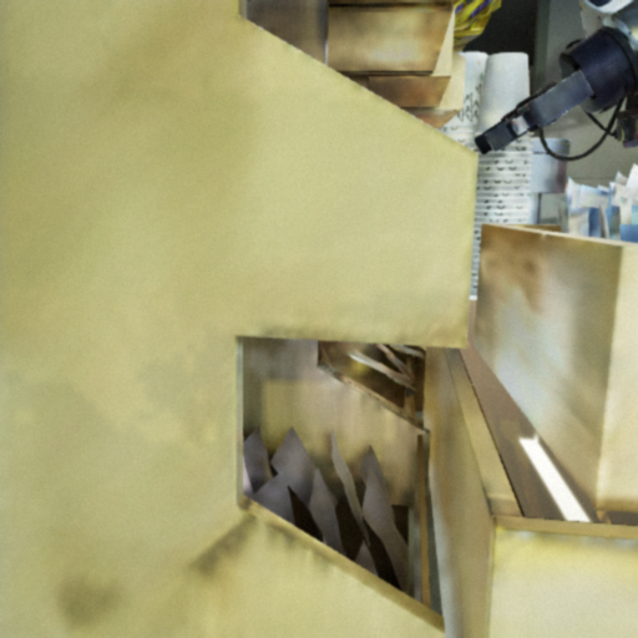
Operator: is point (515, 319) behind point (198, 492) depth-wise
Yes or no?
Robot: Yes
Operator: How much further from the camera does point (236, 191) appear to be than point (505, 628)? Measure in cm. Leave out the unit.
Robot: 2.3
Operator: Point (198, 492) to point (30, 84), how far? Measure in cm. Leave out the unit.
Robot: 11.9
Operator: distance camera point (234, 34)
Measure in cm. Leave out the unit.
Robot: 15.8
